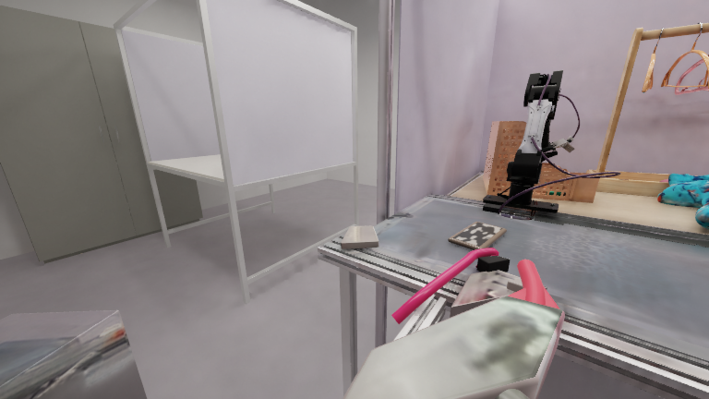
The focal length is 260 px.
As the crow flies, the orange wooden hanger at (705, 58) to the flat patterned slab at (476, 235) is 960 mm.
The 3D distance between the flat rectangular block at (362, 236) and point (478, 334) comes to 419 mm.
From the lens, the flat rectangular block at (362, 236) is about 608 mm away.
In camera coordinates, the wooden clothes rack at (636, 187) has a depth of 970 mm.
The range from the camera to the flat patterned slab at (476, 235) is 615 mm.
